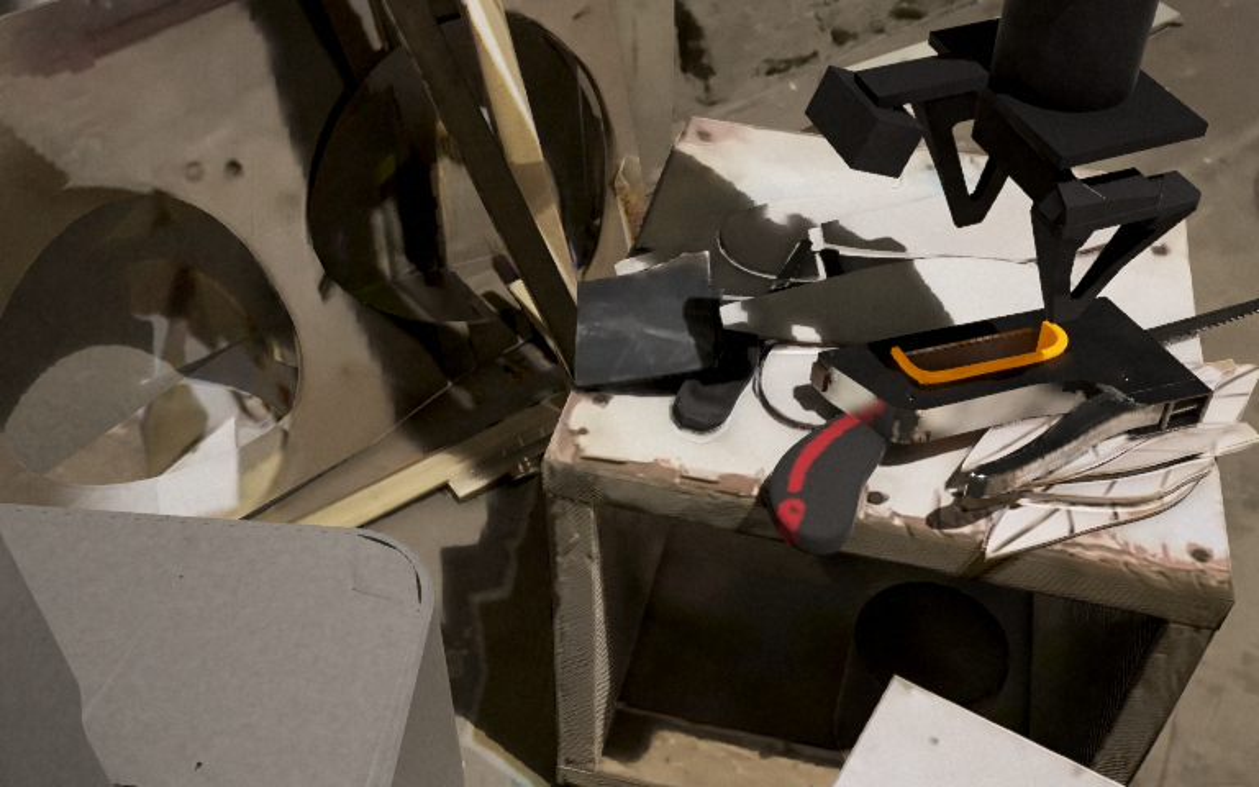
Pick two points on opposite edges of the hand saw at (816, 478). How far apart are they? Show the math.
Actual size ≈ 4.1 cm
Opposite edges: (778, 461), (860, 499)
Size in the image = √((860 - 778)² + (499 - 461)²) = 90 px
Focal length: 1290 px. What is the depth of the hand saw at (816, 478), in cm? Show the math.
Depth = focal length · actual size / size in the image = 1290 · 4.1 / 90 = 58.8 cm
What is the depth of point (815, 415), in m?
0.634
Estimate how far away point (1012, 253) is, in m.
0.720
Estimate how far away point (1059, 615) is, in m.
0.806
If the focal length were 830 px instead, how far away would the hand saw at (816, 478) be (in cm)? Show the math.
Depth = focal length · actual size / size in the image = 830 · 4.1 / 90 = 37.8 cm
